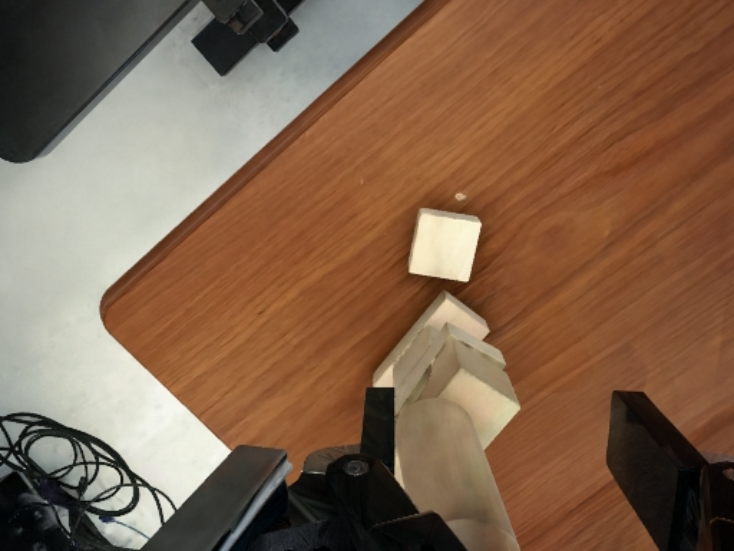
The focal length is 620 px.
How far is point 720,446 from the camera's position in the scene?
13.43 inches

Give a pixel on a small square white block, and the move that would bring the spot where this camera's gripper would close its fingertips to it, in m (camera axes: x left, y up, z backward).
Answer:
(432, 244), offset (0.004, 0.052, -0.130)

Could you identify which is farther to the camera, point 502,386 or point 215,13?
point 215,13

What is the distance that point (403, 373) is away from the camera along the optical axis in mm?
293

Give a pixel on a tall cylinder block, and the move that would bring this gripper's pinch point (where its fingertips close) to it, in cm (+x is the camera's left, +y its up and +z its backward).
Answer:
[469, 491], offset (0.3, -3.0, -3.0)

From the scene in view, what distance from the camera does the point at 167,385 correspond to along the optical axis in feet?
1.11

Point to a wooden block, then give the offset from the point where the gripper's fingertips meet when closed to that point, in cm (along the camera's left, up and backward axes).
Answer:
[458, 368], offset (0.0, 0.2, -7.1)

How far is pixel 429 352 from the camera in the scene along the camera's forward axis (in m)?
0.28

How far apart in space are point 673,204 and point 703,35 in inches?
3.01

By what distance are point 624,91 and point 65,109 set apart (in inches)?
11.37

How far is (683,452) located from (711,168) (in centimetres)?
21.3

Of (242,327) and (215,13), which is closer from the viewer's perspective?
(215,13)

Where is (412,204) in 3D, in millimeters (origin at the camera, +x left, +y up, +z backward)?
(-22, 35, -305)

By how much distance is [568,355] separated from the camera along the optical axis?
12.88 inches

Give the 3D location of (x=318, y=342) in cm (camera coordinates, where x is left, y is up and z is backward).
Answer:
(2.5, -3.5, -32.9)

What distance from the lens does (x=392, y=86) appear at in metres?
0.29

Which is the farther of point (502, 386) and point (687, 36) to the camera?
point (687, 36)

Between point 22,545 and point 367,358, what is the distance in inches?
45.96

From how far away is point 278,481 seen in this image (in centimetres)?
11.1

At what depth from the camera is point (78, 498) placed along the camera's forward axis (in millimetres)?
1236
